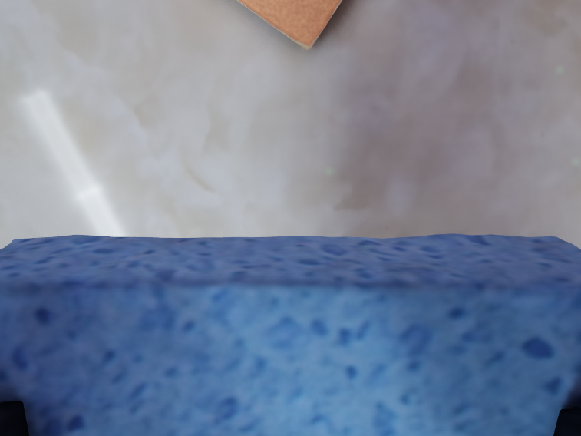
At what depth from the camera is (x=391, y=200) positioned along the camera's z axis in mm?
187

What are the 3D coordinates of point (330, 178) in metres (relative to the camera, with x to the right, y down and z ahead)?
(0.016, -0.016, 0.185)

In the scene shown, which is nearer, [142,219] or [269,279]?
[269,279]

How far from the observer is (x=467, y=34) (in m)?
0.172

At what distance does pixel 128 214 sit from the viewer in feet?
0.615

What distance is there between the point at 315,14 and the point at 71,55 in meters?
0.095

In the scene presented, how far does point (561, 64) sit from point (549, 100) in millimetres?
14

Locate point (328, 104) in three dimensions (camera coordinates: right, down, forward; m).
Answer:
(0.015, -0.045, 0.177)

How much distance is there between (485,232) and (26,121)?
19.0 centimetres

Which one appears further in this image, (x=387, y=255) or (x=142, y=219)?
(x=142, y=219)

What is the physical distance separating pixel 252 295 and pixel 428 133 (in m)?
0.150

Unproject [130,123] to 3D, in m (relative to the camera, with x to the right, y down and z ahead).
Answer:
(-0.064, -0.037, 0.178)

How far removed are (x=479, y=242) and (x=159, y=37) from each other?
15.0 cm

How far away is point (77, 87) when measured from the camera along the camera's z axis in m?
0.174

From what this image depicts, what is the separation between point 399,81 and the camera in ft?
0.576

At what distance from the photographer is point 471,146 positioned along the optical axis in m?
0.182

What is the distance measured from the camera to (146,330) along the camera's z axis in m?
0.050

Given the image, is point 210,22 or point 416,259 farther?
point 210,22

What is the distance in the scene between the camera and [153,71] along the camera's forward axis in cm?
17.3

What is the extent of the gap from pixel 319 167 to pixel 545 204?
0.302 feet

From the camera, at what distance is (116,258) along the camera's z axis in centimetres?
5.5
